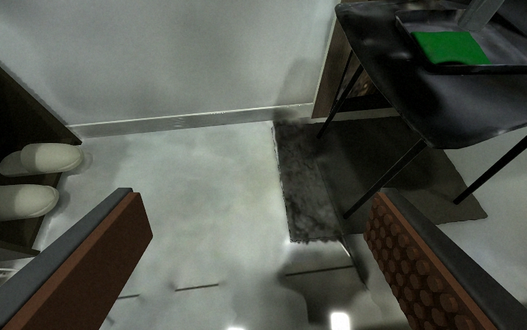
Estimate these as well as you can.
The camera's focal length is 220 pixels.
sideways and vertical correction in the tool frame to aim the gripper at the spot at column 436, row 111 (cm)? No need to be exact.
right 27cm / down 3cm
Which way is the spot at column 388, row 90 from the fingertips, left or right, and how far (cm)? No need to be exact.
right 21cm
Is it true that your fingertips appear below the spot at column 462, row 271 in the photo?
no
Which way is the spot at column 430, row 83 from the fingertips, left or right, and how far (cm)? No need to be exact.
right 28cm
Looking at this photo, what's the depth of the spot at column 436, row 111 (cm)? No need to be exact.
34cm
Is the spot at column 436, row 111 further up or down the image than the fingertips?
up
